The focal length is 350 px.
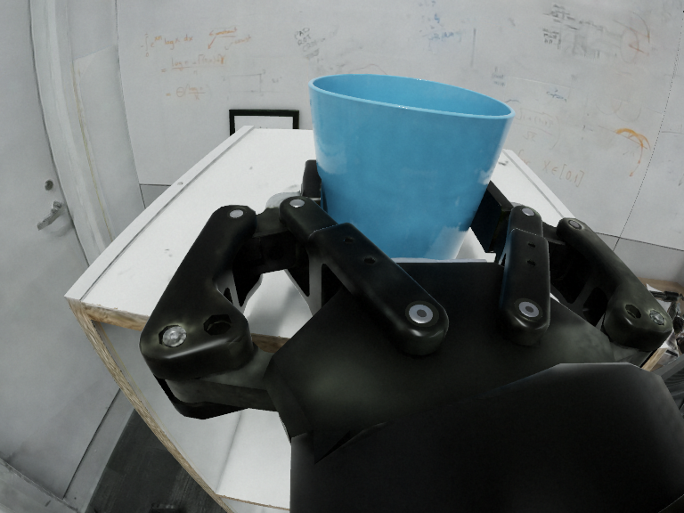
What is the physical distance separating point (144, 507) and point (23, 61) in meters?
1.763

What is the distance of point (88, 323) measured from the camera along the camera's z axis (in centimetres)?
14.6

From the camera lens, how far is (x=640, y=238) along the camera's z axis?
3.948ft

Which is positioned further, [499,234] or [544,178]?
[544,178]

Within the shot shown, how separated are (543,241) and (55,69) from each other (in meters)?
1.378

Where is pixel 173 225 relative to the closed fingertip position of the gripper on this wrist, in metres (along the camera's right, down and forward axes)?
(-0.126, 0.018, 0.038)

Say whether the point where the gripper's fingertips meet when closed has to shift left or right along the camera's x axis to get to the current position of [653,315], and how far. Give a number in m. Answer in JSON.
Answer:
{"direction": "right", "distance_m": 0.064}

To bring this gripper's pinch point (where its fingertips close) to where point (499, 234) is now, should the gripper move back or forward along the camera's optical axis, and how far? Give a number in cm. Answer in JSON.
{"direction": "back", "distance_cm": 3.3}

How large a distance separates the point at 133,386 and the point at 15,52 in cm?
129.6

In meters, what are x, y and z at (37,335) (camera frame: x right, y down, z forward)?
(-1.160, 0.301, 0.962)

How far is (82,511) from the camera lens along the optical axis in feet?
3.069

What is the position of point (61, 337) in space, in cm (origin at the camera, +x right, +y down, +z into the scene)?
(-115.4, 33.5, 109.2)

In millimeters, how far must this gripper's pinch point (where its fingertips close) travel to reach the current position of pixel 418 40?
1048

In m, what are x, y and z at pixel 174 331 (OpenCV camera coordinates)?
(-0.034, 0.015, 0.064)

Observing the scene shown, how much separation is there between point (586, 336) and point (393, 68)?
3.751 ft

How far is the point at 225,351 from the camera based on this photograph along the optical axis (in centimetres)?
6.4

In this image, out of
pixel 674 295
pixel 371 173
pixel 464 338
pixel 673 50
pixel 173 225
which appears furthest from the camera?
pixel 674 295

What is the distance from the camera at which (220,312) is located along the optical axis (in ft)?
0.228

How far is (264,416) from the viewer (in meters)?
0.404

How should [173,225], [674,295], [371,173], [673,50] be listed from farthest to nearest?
1. [674,295]
2. [673,50]
3. [173,225]
4. [371,173]

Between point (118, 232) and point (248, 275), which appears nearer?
point (248, 275)

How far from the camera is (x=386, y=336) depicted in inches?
2.78

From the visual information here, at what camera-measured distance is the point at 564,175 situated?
44.41 inches

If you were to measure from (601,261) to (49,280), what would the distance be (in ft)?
5.039

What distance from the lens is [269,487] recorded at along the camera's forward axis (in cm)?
32.6

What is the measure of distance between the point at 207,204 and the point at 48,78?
1210mm

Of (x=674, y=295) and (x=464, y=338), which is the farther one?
(x=674, y=295)
